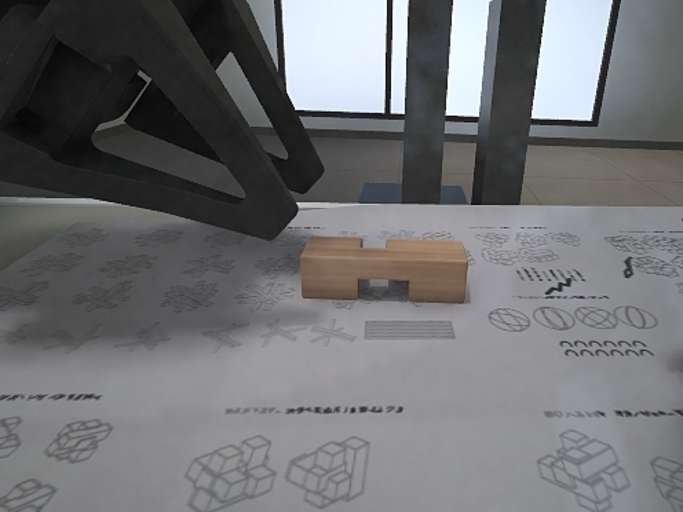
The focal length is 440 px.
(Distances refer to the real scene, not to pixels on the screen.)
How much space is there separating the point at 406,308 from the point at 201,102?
0.097m

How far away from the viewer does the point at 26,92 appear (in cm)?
11.5

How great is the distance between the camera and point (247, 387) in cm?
13.4

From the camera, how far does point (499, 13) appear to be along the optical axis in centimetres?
40.0

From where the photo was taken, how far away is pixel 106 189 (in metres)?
0.132

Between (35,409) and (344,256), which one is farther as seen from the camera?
(344,256)

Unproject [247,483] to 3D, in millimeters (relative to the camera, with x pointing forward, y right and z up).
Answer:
(107, -18, -48)

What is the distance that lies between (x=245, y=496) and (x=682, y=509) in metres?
0.094

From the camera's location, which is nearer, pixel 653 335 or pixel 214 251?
pixel 653 335

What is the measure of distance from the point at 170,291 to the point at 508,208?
18.5 centimetres

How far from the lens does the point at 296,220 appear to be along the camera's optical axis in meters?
0.242

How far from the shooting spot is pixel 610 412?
115 mm

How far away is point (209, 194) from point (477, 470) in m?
0.103

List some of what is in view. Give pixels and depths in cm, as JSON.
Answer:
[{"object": "light wooden burr stick", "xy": [332, 267], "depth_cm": 16.5}]

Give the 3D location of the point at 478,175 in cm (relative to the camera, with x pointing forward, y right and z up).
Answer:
(51.2, 17.6, 10.3)

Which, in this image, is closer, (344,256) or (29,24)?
(29,24)

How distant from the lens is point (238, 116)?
0.413ft

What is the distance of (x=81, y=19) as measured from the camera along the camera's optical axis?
0.337ft
